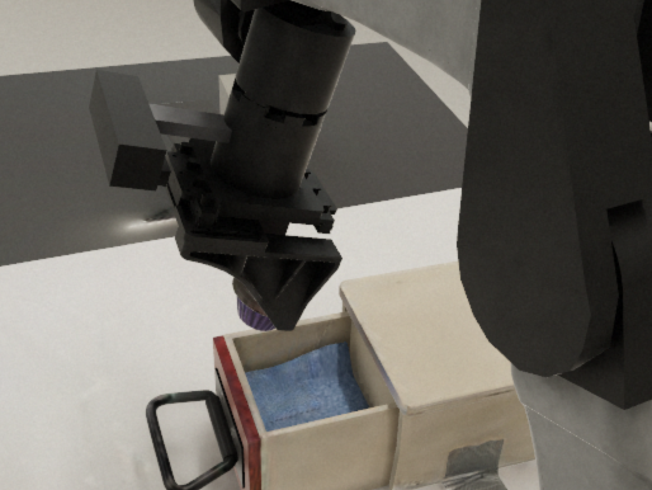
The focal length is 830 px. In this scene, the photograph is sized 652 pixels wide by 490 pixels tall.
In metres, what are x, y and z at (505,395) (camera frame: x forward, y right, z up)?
(0.614, 0.131, -0.110)

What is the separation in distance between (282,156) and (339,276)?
41.4 cm

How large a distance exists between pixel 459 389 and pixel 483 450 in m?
0.080

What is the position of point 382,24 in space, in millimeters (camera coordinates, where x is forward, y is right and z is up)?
(331, 22, 87)

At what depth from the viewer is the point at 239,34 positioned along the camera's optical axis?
492 millimetres

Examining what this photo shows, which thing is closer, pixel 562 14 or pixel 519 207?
pixel 562 14

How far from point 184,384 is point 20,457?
15.0cm

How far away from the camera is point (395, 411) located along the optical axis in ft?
2.008

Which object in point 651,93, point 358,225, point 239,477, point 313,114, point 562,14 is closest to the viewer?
point 562,14

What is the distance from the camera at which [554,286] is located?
0.778ft

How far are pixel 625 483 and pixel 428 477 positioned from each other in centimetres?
40.7

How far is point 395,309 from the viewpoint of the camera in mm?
674

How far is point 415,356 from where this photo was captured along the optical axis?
0.630 meters

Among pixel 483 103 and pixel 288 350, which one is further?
pixel 288 350

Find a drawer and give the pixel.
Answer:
[301, 475]

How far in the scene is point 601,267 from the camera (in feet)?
0.744

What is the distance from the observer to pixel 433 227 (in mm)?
960

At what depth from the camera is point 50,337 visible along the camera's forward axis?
0.784m
